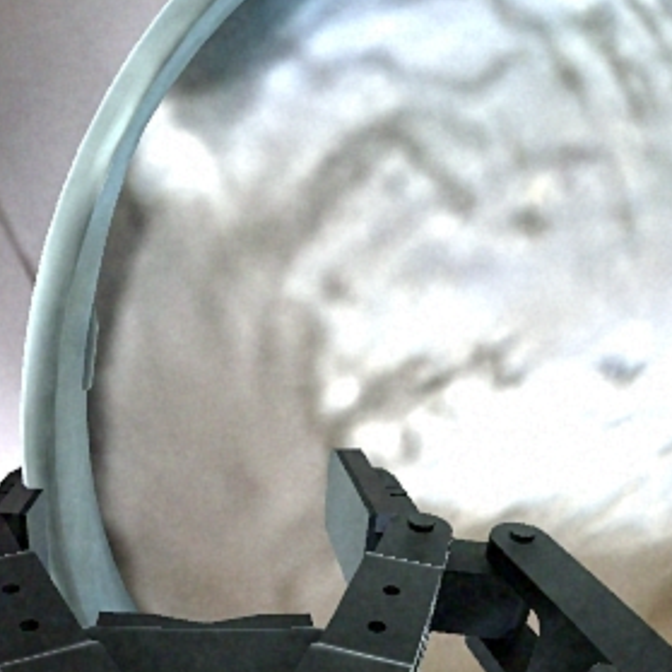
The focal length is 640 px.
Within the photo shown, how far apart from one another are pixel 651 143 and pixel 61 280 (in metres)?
0.159

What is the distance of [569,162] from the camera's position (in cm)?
16.0

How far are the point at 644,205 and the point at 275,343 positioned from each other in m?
0.112

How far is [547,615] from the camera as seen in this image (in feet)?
0.303

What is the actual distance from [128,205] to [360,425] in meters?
0.079

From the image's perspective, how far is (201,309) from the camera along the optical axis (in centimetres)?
14.4

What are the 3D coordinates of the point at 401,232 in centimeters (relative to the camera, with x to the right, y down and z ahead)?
(1.6, -2.5, 15.3)

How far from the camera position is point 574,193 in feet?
0.535

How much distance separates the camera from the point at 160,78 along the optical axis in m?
0.114

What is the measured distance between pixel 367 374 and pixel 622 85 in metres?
0.107

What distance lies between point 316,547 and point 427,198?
96 mm

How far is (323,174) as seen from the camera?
0.143 meters

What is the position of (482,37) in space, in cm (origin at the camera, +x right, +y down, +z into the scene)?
(3.9, -7.2, 14.5)

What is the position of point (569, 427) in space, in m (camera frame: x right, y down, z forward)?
(0.072, 0.026, 0.186)

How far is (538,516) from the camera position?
0.198 metres

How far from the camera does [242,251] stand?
143 millimetres

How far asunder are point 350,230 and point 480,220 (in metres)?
0.034

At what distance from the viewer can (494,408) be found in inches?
6.93
